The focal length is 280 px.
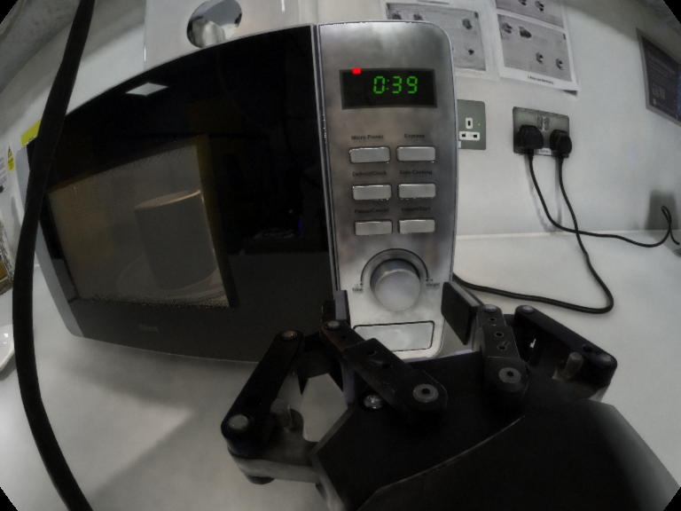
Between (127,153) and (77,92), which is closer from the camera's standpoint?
(127,153)

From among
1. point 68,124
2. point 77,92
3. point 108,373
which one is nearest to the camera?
point 68,124

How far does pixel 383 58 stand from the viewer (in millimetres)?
133

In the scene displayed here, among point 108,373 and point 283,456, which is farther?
point 108,373

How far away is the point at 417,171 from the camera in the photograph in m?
0.158

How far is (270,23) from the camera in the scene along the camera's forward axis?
0.259m

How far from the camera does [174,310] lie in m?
0.206

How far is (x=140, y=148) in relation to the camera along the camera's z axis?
155 millimetres

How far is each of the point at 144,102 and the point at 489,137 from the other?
49.4 cm

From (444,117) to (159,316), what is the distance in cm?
26.5

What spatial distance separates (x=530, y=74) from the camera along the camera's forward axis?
14.30 inches

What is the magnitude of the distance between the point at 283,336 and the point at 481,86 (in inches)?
19.72

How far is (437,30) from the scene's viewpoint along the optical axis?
0.402 ft

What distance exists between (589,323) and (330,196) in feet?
1.016

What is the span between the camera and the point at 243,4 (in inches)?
9.65

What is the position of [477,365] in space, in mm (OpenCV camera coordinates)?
(46, 37, 83)

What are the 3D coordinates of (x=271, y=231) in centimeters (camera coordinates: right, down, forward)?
(-4.3, -1.5, 17.5)
